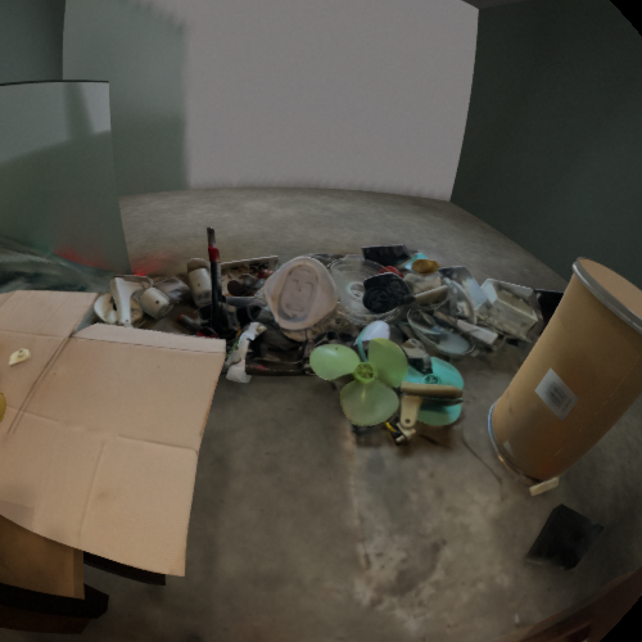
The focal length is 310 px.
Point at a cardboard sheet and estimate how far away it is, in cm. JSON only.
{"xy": [84, 412], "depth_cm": 37.8}
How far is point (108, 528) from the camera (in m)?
0.255
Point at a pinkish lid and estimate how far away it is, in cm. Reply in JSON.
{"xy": [303, 286], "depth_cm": 121.4}
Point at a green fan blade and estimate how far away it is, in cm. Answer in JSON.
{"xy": [373, 396], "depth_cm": 99.5}
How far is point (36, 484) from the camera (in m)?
0.269
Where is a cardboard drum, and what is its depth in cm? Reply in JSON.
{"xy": [564, 408], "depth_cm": 60.0}
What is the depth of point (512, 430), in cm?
78.8
